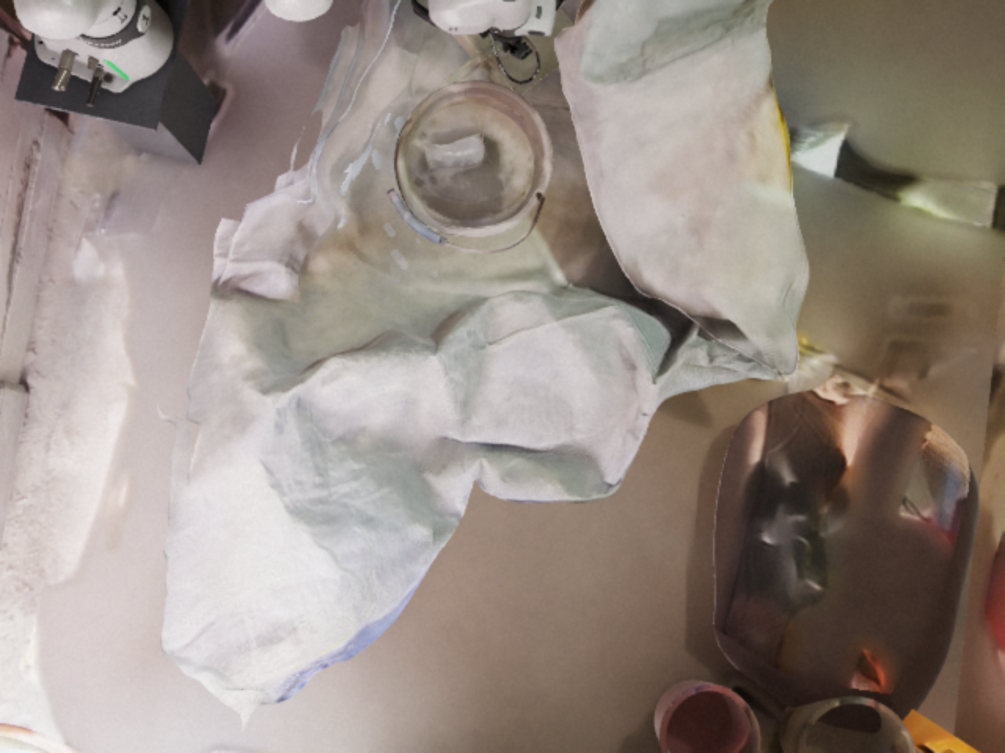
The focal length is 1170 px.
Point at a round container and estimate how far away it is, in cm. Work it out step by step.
Pixel: (443, 192)
Endpoints: (395, 146), (547, 184)
Apparent size = √((547 − 395)² + (184 − 146)²) = 157 px
True size ≈ 28.5 cm
Distance from the camera = focal length × true size ÷ apparent size = 1170 × 28.5 ÷ 157 = 212.4 cm
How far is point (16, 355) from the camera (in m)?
2.266
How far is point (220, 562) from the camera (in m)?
2.049
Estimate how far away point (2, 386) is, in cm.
218.4
